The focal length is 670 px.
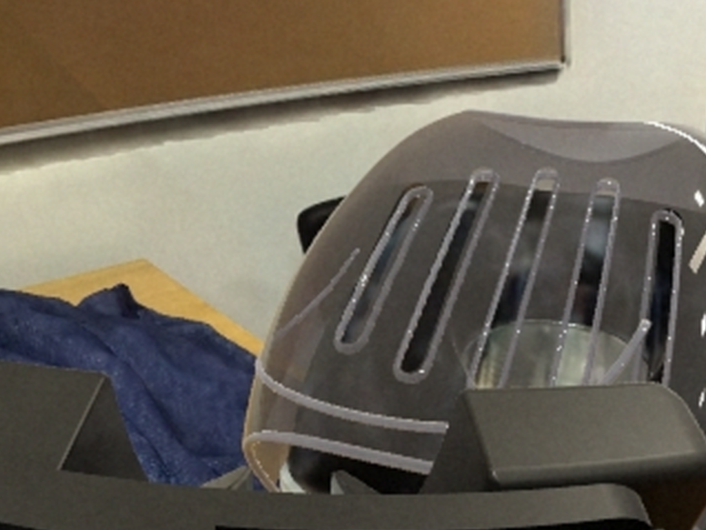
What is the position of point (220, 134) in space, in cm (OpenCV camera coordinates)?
(-18.3, -18.0, 90.1)

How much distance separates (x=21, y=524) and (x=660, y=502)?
1.75 inches

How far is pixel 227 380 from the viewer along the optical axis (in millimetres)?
529

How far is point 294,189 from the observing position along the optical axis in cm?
100.8

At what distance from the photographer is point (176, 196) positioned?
886mm

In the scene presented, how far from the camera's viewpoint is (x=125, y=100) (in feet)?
2.578

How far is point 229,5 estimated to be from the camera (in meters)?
0.837

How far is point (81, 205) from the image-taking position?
2.629 ft

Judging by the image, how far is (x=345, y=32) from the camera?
970 millimetres

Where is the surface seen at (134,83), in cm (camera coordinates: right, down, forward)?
(-27.5, -22.5, 78.6)

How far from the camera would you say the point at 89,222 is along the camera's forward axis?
816 mm

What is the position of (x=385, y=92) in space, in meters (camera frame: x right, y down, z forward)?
(0.054, -0.283, 1.069)

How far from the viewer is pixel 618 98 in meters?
1.564

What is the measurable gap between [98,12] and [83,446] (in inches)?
31.75
